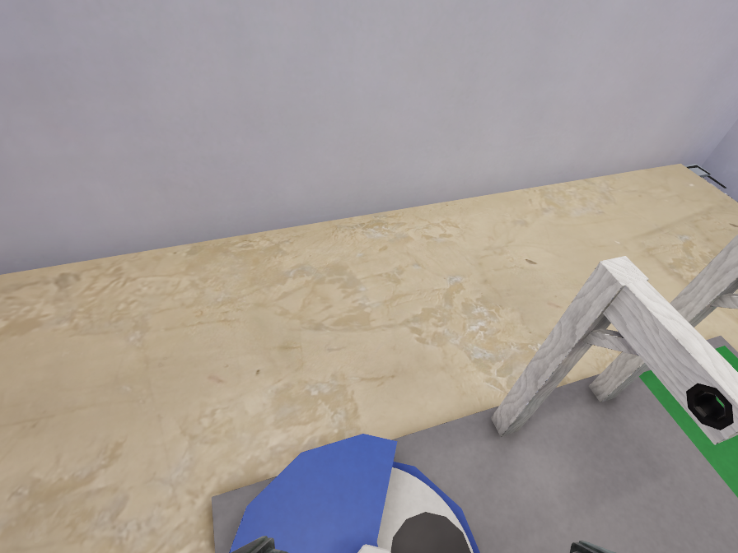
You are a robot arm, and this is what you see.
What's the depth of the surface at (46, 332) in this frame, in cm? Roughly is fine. 40 cm.
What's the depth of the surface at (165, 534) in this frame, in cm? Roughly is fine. 30 cm.
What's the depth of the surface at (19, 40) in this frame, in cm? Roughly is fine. 32 cm.
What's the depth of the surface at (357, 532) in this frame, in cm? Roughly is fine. 26 cm.
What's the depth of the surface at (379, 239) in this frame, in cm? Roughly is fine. 52 cm.
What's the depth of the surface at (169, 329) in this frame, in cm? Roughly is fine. 41 cm.
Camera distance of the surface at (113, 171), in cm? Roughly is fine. I'd estimate 41 cm.
